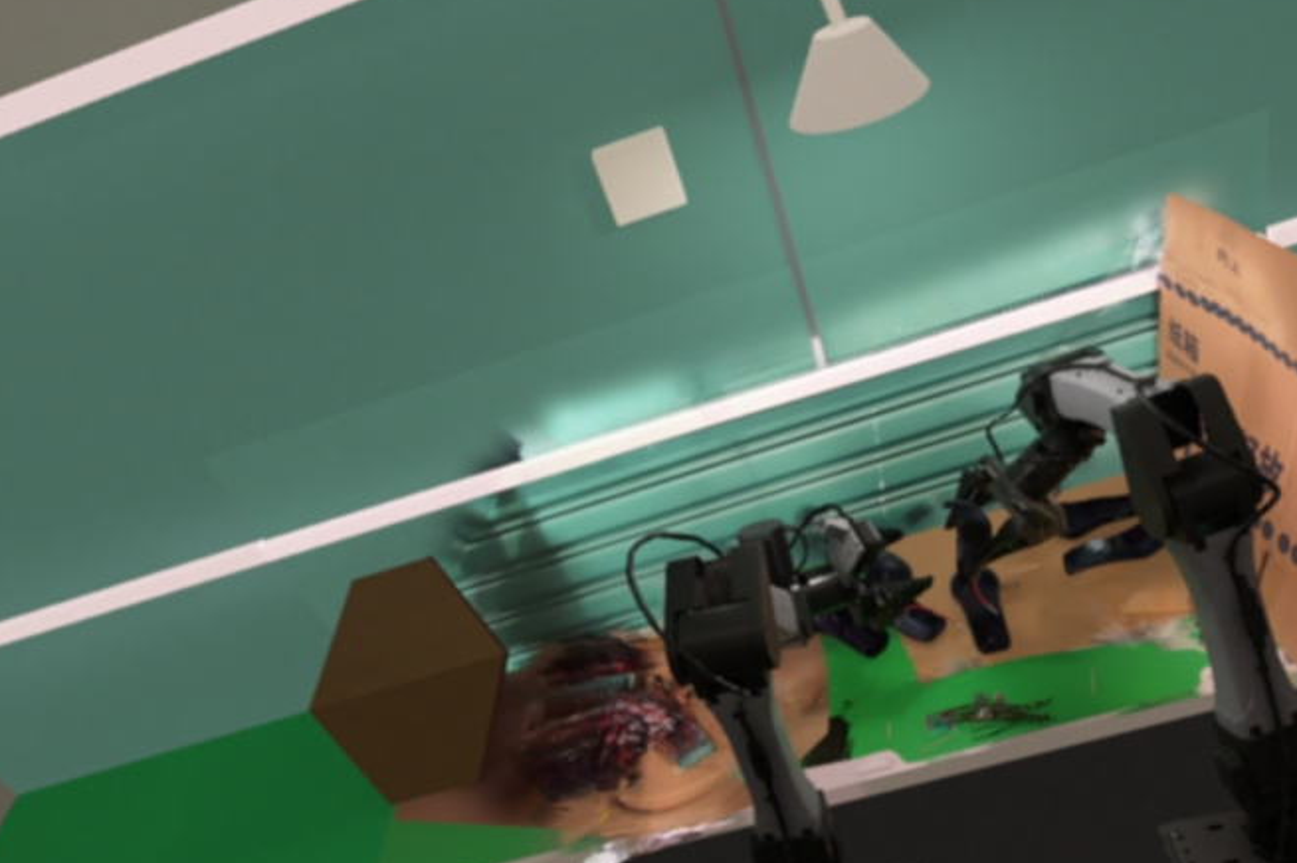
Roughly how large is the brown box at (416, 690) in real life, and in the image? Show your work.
Real span ≈ 31.7 cm
Edges: (344, 602), (484, 773)
Span in pixels = √((484 − 344)² + (773 − 602)²) = 221 px
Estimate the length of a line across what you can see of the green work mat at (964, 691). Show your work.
Real span ≈ 44.0 cm
Edges: (828, 699), (1199, 678)
Span in pixels = √((1199 − 828)² + (699 − 678)²) = 372 px
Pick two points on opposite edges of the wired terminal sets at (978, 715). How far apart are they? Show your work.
Real span ≈ 14.2 cm
Edges: (927, 715), (1049, 715)
Span in pixels = 1049 − 927 = 122 px
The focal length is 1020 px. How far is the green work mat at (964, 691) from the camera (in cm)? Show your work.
Distance = focal length × real span / span in pixels = 1020 × 44.0 / 372 = 120.6 cm
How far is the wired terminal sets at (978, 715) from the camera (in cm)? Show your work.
Distance = focal length × real span / span in pixels = 1020 × 14.2 / 122 = 118.7 cm
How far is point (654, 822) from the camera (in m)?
1.263
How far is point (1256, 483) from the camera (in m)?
0.884
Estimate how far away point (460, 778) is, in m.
1.401
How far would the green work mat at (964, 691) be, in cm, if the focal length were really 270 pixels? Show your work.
Distance = focal length × real span / span in pixels = 270 × 44.0 / 372 = 31.9 cm
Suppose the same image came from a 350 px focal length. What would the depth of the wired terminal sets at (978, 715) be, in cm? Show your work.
Distance = focal length × real span / span in pixels = 350 × 14.2 / 122 = 40.7 cm
